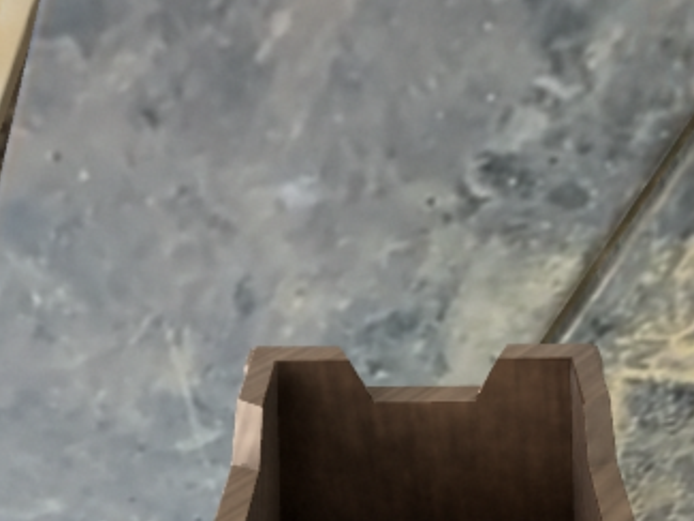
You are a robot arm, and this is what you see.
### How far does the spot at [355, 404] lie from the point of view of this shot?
146 millimeters.

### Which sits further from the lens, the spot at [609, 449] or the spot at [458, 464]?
The spot at [458, 464].

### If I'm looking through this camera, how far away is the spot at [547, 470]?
151 millimeters.

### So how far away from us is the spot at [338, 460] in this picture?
153 millimeters.

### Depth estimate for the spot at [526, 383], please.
140 millimeters.

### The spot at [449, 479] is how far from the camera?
154 millimeters.

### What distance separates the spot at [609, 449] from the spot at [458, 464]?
33 millimeters.

